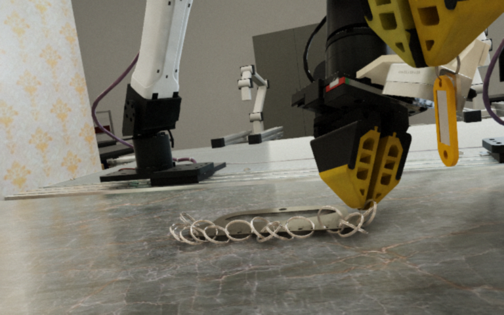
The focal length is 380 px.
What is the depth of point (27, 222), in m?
0.483
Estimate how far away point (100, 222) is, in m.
0.432
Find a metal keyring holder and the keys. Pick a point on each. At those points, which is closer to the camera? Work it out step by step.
Metal keyring holder: at (222, 228), depth: about 31.8 cm
Keys: at (446, 109), depth: about 20.1 cm
Depths: 20.1 < 31.8
Closer to the camera: keys
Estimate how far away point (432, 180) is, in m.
0.420
